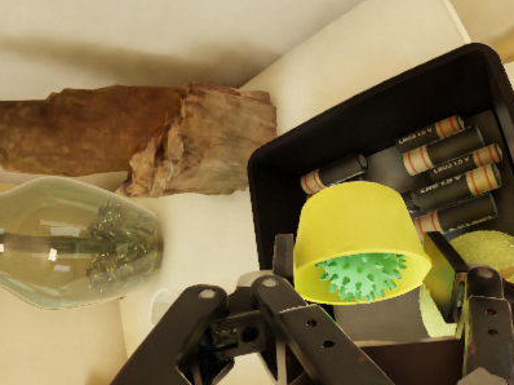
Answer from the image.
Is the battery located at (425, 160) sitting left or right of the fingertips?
The battery located at (425, 160)? right.

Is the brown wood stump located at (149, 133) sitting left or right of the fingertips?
The brown wood stump located at (149, 133)? left.

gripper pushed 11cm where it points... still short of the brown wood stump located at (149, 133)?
Yes

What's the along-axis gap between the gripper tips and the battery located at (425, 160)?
Looks like 7.0cm.

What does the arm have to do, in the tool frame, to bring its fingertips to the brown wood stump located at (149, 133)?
You'd move 13.4cm left, 3.0cm up and 14.3cm forward.

